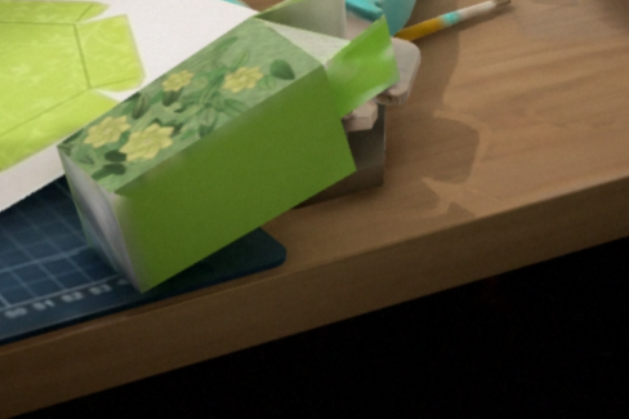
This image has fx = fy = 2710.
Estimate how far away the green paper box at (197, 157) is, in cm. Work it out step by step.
Physical size ≈ 11.5 cm
Edges: (82, 228), (391, 40)
Apparent size = sqrt((391 - 82)^2 + (228 - 40)^2) = 362 px
Depth = focal length * physical size / apparent size = 2710 * 11.5 / 362 = 86.1 cm
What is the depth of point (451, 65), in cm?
101.2
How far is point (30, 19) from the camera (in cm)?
100.1
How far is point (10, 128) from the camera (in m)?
0.93
